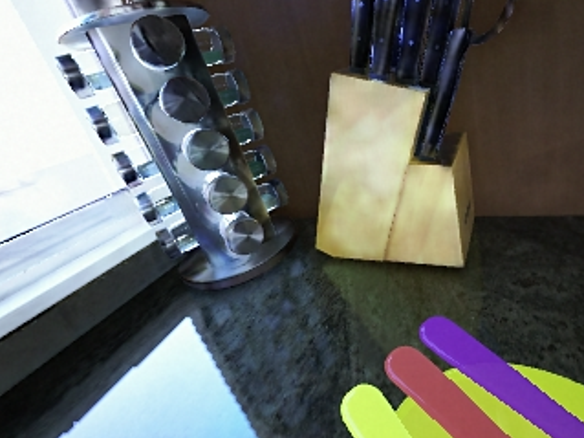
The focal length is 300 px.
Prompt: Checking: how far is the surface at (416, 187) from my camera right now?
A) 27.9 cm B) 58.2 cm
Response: A)

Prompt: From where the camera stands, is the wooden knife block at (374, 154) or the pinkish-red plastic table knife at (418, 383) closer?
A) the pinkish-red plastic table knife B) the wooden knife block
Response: A)

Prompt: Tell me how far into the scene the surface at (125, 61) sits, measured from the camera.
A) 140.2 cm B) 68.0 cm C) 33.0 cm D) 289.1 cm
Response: C)

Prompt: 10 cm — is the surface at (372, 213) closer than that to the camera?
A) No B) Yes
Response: A)

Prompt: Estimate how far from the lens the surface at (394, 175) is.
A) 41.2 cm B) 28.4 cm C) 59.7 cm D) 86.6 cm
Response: B)

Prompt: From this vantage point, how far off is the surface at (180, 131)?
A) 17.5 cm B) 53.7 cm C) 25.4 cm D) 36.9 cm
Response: D)

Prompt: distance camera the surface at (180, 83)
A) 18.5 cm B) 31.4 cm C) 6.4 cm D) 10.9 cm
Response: B)

